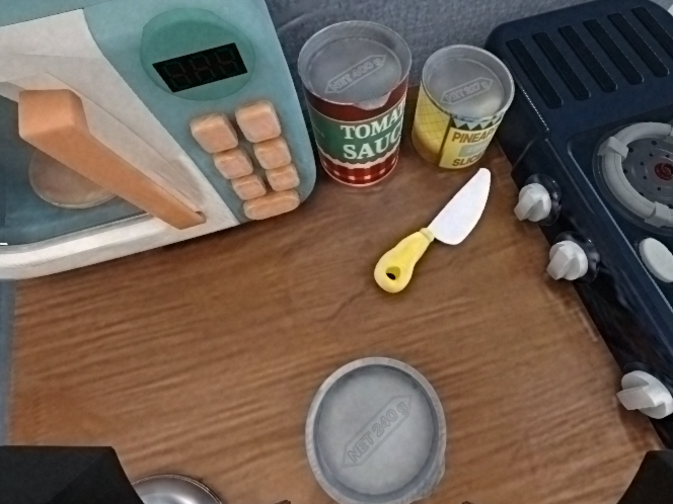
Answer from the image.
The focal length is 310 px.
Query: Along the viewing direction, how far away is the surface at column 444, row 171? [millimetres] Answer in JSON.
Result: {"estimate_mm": 253}
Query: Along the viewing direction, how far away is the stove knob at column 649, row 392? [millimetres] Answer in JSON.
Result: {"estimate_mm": 152}
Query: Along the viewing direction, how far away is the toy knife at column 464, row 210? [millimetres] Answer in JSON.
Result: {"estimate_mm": 233}
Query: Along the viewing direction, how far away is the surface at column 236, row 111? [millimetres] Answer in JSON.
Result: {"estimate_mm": 155}
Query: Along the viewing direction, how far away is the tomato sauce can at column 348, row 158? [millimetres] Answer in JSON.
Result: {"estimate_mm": 223}
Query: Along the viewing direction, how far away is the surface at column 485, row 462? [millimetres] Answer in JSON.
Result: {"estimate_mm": 174}
